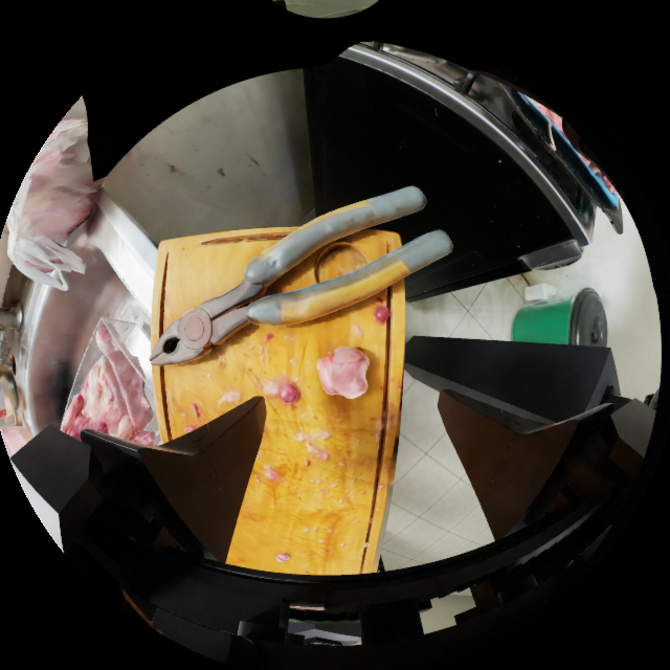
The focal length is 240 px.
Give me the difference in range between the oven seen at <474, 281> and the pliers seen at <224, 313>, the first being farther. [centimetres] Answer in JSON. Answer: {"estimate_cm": 31.9}
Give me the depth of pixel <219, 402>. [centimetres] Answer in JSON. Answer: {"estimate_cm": 14.3}
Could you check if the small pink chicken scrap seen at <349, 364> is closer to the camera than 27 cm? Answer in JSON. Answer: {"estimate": true}
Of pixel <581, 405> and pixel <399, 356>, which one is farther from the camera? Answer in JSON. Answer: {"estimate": "pixel <581, 405>"}
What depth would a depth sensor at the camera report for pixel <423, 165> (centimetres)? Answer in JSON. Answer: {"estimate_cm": 28.0}
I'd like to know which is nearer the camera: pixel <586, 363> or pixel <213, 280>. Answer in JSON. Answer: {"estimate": "pixel <213, 280>"}
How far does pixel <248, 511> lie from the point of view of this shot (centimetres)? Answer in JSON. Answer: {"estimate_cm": 14.5}
